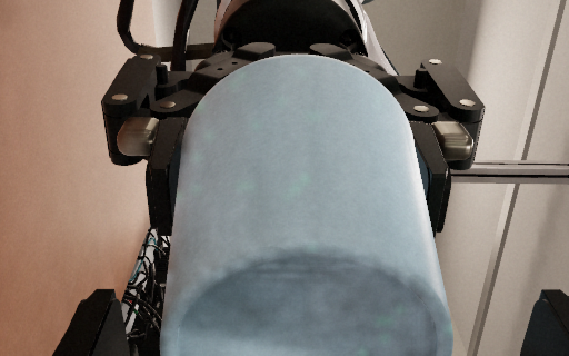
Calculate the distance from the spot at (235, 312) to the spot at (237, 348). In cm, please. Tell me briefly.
Straight line: 1.0 cm.
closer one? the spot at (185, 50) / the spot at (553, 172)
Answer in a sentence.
The spot at (185, 50) sits closer.
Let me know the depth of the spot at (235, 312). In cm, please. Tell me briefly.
10.9 cm from the camera.
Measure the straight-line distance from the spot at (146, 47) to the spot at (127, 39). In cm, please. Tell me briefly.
About 1.1 cm apart.
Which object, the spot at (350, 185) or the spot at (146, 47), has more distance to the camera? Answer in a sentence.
It's the spot at (146, 47).
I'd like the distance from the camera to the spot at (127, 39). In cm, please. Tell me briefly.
Estimated at 29.4 cm.
